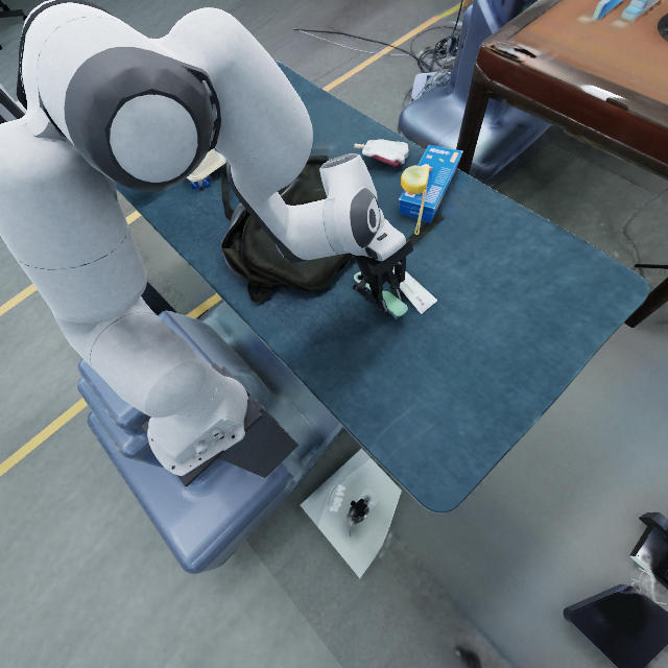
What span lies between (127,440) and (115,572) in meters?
0.864

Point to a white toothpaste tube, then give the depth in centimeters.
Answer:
[416, 293], 92.9 centimeters

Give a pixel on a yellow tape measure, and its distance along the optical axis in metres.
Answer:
[420,181], 0.981 metres

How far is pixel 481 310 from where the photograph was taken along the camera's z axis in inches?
35.62

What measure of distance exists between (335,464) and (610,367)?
113.8 centimetres

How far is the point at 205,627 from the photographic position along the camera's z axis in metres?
1.325

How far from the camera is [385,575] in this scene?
1336 millimetres

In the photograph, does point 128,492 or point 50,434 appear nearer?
point 128,492

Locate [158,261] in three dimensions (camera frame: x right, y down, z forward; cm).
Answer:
(-90.0, -37.1, 203.6)

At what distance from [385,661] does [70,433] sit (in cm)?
147.1

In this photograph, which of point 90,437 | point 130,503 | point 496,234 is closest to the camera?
point 496,234

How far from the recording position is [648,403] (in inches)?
58.58

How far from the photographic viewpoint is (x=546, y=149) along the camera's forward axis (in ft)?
6.862

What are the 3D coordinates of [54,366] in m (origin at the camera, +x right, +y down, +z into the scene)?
(-1.282, 0.151, 1.827)

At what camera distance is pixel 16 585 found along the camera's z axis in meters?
1.443

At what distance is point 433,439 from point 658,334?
1382 millimetres

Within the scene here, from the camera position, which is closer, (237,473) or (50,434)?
(237,473)

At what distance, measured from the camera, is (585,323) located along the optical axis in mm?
866

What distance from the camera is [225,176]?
114.7 centimetres
